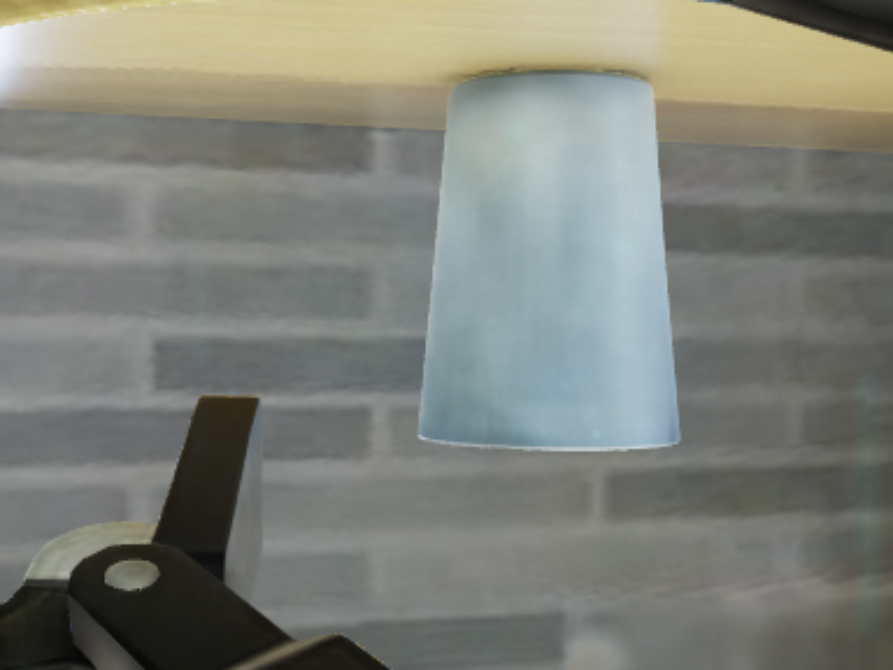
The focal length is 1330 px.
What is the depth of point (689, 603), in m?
0.333
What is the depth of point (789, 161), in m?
0.340
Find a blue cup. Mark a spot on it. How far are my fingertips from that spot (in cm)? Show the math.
Where the fingertips would meet: pixel (602, 417), depth: about 17.1 cm
Blue cup: pixel (566, 189), depth: about 22.8 cm
Ahead = object depth - fingertip depth = 22.8 - 17.1 = 5.7 cm
Right of the fingertips: about 0.4 cm
Down from the fingertips: about -3.6 cm
Total distance = sqrt(ahead^2 + right^2 + down^2) = sqrt(5.7^2 + 0.4^2 + (-3.6)^2) = 6.8 cm
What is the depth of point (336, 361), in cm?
30.7
